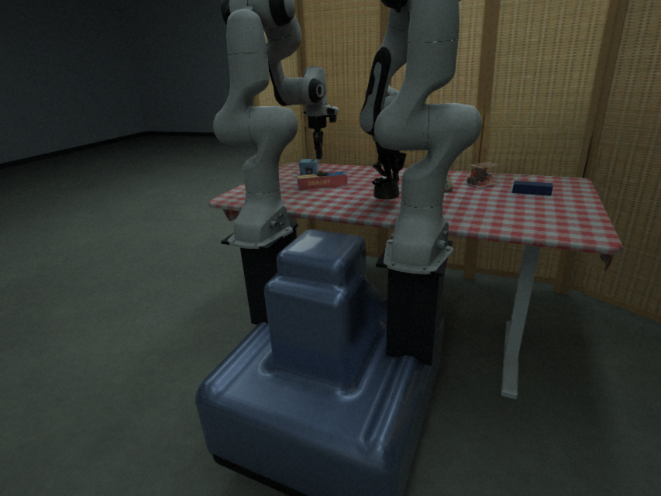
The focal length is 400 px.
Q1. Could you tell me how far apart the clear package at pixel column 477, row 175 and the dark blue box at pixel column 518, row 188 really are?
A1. 0.16m

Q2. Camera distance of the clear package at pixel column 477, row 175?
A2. 1.63m

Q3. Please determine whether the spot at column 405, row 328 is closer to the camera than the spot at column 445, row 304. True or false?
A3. True

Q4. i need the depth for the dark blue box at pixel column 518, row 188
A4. 1.54m

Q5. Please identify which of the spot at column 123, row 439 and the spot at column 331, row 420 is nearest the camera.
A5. The spot at column 331, row 420

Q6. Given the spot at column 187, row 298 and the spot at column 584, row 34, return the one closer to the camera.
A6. The spot at column 584, row 34

